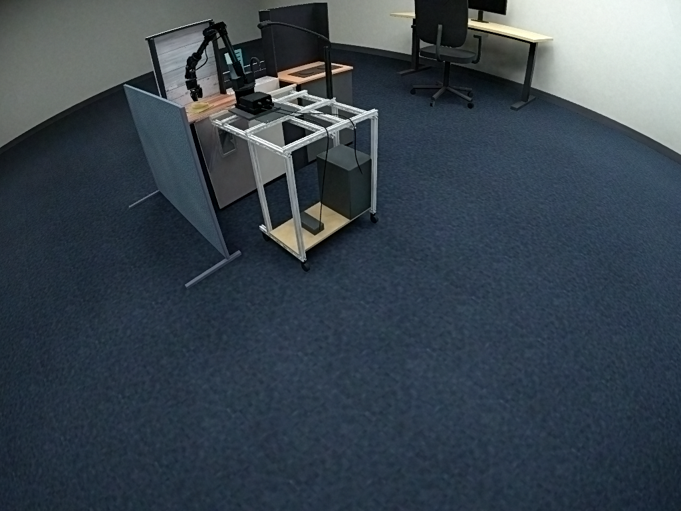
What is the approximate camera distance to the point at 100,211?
1938 mm

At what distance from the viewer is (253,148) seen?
4.174 ft

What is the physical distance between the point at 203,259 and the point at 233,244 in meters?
0.161

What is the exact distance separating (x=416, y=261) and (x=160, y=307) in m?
1.128

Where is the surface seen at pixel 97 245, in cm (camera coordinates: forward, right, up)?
(169.2, -140.0, 5.9)

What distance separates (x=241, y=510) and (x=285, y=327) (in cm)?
67.3

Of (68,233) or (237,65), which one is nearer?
(237,65)

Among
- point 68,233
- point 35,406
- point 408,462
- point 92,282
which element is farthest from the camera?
point 68,233

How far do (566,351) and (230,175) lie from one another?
5.781 feet

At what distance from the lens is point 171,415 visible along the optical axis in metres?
1.020

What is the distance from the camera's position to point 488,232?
63.97 inches

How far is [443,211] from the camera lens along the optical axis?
1.755 m

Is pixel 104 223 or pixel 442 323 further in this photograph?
pixel 104 223

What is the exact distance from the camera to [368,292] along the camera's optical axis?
4.567 feet

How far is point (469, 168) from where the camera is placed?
206.7 centimetres

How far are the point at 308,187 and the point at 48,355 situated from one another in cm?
162.7

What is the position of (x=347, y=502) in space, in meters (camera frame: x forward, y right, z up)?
(0.827, 0.020, -0.700)

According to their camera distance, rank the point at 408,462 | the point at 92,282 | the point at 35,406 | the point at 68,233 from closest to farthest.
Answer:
the point at 408,462 < the point at 35,406 < the point at 92,282 < the point at 68,233

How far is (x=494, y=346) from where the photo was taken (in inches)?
46.17

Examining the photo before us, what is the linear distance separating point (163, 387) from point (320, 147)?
5.345ft

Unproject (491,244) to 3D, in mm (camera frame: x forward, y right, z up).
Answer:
(1563, 717, 52)

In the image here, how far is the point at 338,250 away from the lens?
5.163 ft

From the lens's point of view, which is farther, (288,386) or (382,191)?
(382,191)
